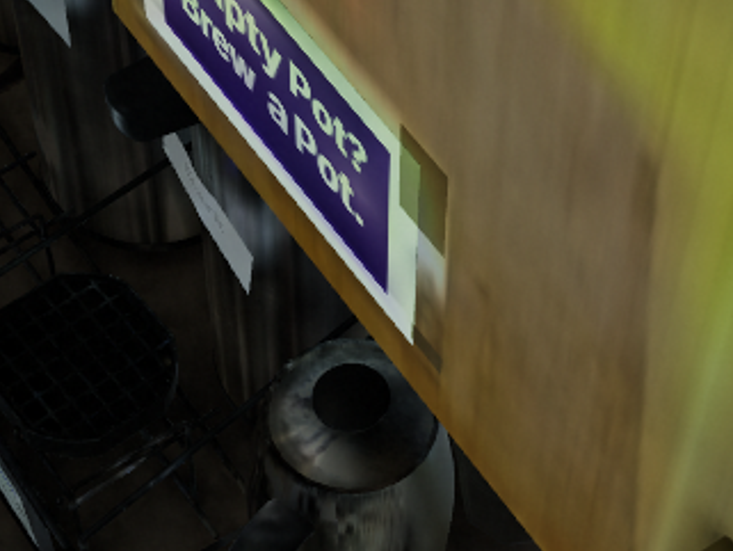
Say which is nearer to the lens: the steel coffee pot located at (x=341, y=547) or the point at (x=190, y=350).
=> The steel coffee pot located at (x=341, y=547).
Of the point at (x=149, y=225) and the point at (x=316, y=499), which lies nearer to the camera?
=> The point at (x=316, y=499).
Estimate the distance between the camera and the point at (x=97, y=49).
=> 4.4 feet.
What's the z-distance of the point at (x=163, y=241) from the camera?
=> 4.9 feet.
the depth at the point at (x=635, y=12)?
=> 2.1 feet.
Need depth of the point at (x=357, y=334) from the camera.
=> 4.3 feet.
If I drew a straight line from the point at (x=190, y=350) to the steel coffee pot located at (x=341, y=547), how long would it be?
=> 0.9 feet.
